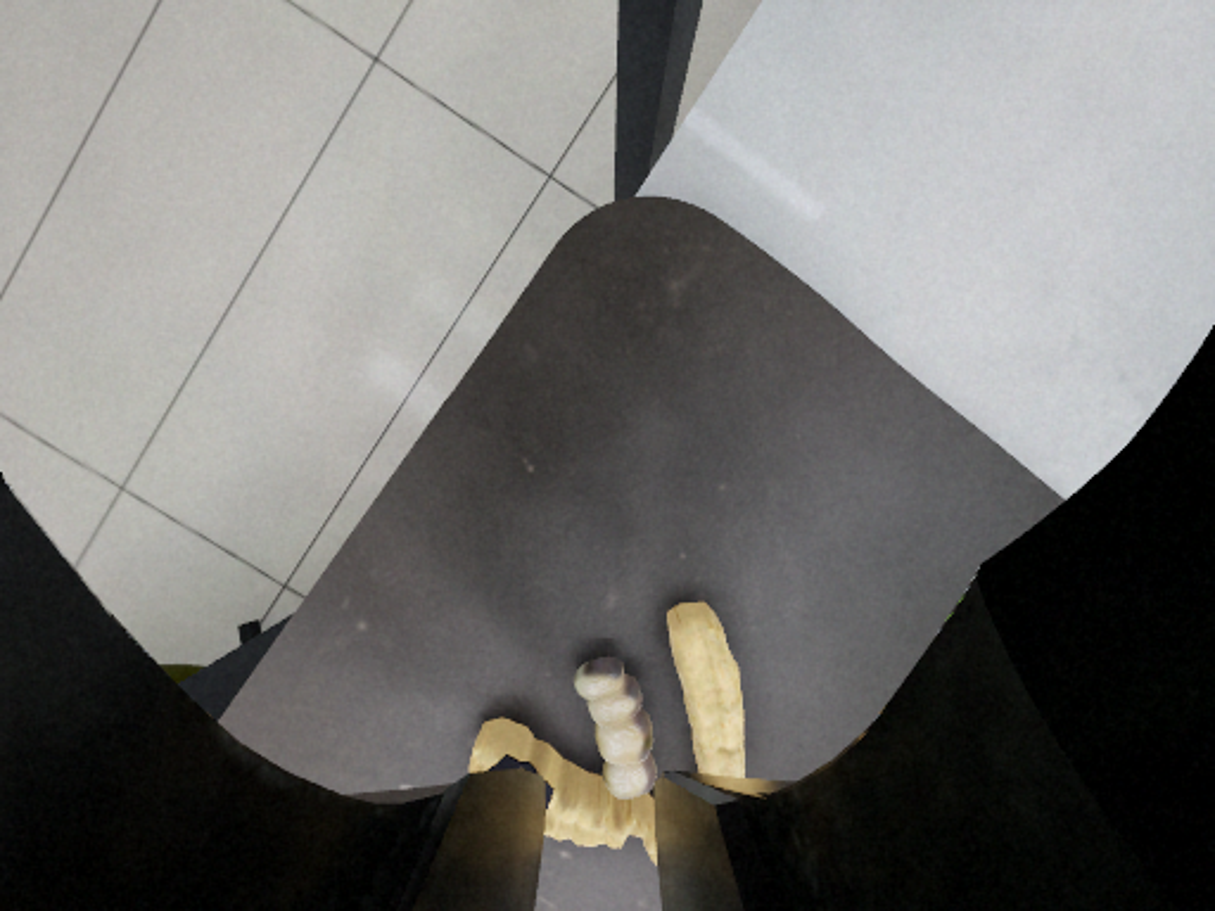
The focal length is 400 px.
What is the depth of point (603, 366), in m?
0.098
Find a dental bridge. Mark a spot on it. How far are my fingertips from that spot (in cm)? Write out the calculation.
Where the fingertips would meet: at (595, 764), depth ≈ 8.0 cm
Dental bridge: at (615, 715), depth ≈ 9.7 cm
Ahead = object depth - fingertip depth = 9.7 - 8.0 = 1.7 cm
Right of the fingertips ≈ 0.4 cm
Down from the fingertips ≈ 0.1 cm
Straight-line distance = √(ahead² + right² + down²) = √(1.7² + 0.4² + 0.1²) = 1.7 cm
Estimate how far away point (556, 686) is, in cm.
10.5
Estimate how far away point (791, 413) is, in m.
0.099
